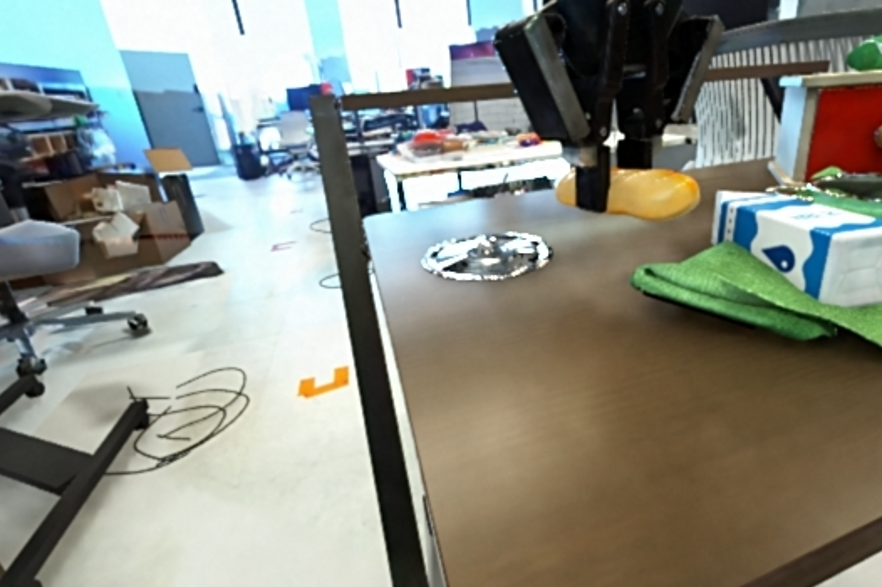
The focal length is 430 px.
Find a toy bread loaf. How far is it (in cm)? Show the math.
Position in the image: (661, 205)
Opposite edges: (608, 193), (698, 196)
Size in pixels = √((698 - 608)² + (196 - 193)²) = 90 px
Physical size ≈ 4.6 cm
Distance from the camera = focal length · physical size / size in pixels = 430 · 4.6 / 90 = 22.0 cm
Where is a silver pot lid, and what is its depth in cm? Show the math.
Position in the image: (493, 264)
Opposite edges: (422, 263), (552, 251)
Size in pixels = √((552 - 422)² + (263 - 251)²) = 131 px
Physical size ≈ 9.7 cm
Distance from the camera = focal length · physical size / size in pixels = 430 · 9.7 / 131 = 31.8 cm
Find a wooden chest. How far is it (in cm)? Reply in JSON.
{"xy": [788, 136], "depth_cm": 48.5}
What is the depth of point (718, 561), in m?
0.110
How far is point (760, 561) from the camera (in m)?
0.109
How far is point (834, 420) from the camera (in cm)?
15.2
